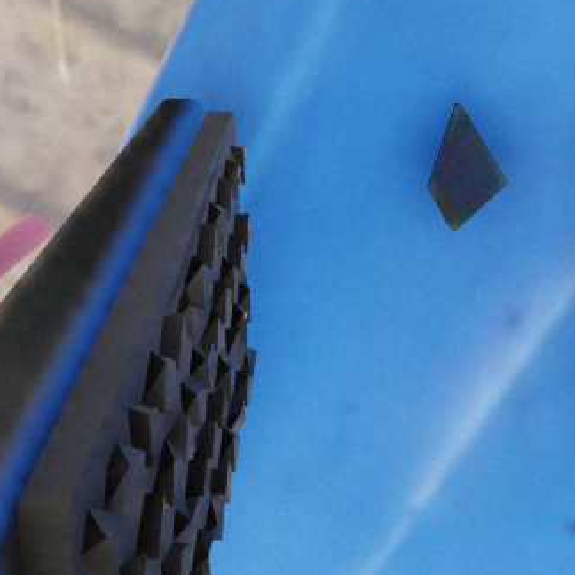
**Question:** At what distance from the camera does the black scrap located at (478, 171) appear?
(a) 19 inches
(b) 2 inches
(c) 4 inches
(d) 9 inches
**Answer:** c

**Question:** Pick the nearer of the spot at pixel (133, 173) and the spot at pixel (15, 556).
(a) the spot at pixel (15, 556)
(b) the spot at pixel (133, 173)
**Answer:** a

**Question:** What's the depth to the spot at pixel (201, 251)?
(a) 3 inches
(b) 2 inches
(c) 1 inch
**Answer:** a

